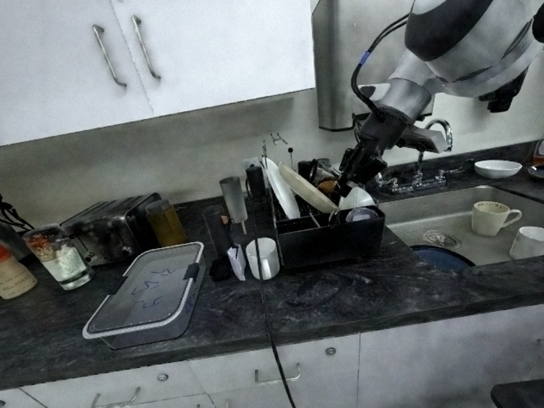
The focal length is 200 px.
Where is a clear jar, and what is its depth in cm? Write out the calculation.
Position in the image: (58, 262)
Endpoints: (38, 227), (81, 285)
Span in pixels = sqrt((81 - 38)**2 + (285 - 227)**2) = 72 px
Physical span ~ 22.0 cm
Depth = focal length * physical span / span in pixels = 200 * 22.0 / 72 = 61.1 cm
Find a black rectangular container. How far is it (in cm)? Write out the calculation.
Position in the image: (352, 241)
Endpoints: (279, 245), (384, 227)
Span in pixels = sqrt((384 - 279)**2 + (245 - 227)**2) = 107 px
Physical span ~ 25.3 cm
Depth = focal length * physical span / span in pixels = 200 * 25.3 / 107 = 47.3 cm
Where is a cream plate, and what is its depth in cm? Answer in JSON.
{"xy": [313, 197], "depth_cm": 47.4}
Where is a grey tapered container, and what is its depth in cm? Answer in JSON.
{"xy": [238, 201], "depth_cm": 83.2}
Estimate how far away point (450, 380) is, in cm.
55.5
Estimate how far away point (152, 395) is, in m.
0.506
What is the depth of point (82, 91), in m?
0.461
